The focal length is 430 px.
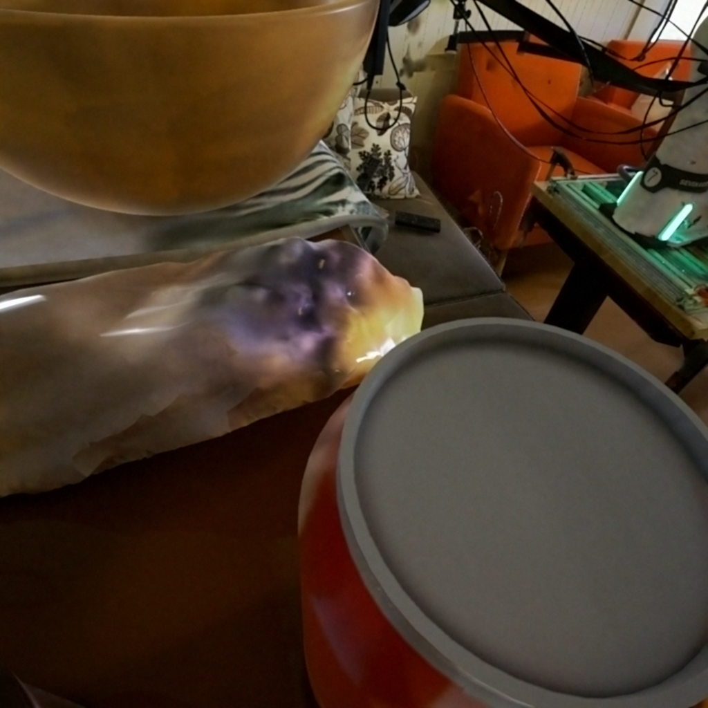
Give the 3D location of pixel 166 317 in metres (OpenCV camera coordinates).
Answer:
(-0.061, -0.012, 0.141)

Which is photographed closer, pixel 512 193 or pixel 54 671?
pixel 54 671

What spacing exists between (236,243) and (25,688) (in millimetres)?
242

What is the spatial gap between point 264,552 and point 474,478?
0.414 feet

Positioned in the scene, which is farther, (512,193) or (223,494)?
(512,193)

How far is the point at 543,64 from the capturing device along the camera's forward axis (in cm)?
178.5

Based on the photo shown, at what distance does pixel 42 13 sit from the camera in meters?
0.150

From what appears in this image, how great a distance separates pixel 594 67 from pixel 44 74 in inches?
33.74

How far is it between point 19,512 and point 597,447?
197mm

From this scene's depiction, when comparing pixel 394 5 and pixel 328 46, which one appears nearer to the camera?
pixel 328 46

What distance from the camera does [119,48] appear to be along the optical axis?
0.158m

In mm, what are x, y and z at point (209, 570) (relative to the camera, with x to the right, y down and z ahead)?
(-52, 78, 156)

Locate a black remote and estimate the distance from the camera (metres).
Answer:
[431, 222], 1.484 metres

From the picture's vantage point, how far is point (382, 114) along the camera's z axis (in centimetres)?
155.5

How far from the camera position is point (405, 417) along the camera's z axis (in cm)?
6.7

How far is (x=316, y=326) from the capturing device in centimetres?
15.2

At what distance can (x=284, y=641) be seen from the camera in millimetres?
143

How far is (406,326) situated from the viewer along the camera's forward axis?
0.184 meters
